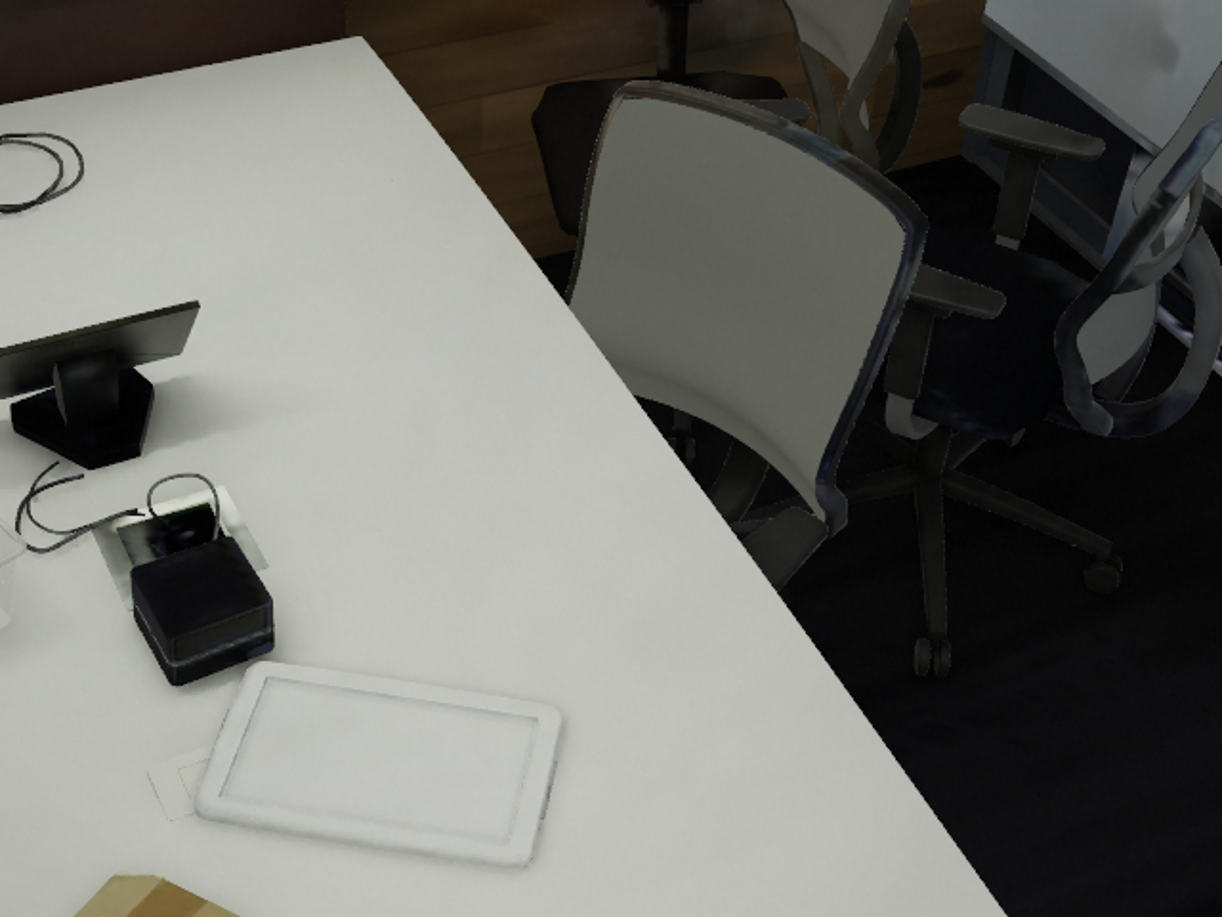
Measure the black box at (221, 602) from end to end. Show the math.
True span ≈ 14.3 cm
Endpoints: (141, 632), (265, 586)
Span in pixels = √((265 - 141)² + (632 - 586)²) = 132 px
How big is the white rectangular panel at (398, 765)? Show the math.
True span ≈ 34.1 cm
Endpoints: (216, 737), (551, 790)
Span in pixels = √((551 - 216)² + (790 - 737)²) = 339 px
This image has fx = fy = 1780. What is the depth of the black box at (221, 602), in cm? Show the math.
Distance = focal length · true span / span in pixels = 1780 · 14.3 / 132 = 192.8 cm
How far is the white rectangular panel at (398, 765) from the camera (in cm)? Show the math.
Distance = focal length · true span / span in pixels = 1780 · 34.1 / 339 = 179.1 cm
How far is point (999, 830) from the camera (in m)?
2.695
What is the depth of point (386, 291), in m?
2.372
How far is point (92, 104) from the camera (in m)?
2.681
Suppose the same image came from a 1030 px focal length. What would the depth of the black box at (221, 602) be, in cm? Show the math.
Distance = focal length · true span / span in pixels = 1030 · 14.3 / 132 = 111.6 cm
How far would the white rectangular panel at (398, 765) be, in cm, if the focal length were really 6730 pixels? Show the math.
Distance = focal length · true span / span in pixels = 6730 · 34.1 / 339 = 677.0 cm
